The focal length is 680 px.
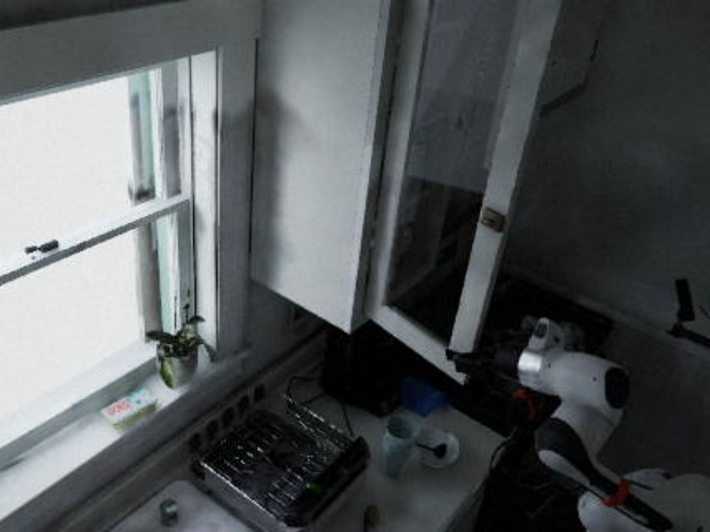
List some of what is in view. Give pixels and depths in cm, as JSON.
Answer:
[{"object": "potted orchid", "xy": [175, 364], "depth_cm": 162.7}, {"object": "light blue cup", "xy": [396, 428], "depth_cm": 184.2}, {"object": "glass cabinet door", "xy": [451, 206], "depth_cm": 132.1}]

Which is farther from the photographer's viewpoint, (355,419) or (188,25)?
(355,419)

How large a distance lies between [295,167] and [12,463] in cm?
87.9

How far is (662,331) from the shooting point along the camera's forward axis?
2.496 meters

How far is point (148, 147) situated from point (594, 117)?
1.535 m

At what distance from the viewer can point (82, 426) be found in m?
1.547

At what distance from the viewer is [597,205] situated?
2463mm

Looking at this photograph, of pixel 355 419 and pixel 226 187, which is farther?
pixel 355 419

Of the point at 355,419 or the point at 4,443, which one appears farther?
the point at 355,419

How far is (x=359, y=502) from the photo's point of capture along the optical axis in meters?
1.787

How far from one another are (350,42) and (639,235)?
1.542m

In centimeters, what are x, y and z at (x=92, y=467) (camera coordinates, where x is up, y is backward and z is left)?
(-46.0, -154.3, 59.9)

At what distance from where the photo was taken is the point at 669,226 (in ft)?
7.684

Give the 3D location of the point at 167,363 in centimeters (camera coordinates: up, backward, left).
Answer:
(-23.1, -161.3, 44.6)

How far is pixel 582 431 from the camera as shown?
1.181 meters

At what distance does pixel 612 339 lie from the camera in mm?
2632

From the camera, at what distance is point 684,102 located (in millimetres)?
2162

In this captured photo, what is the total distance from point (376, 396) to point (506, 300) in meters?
0.705
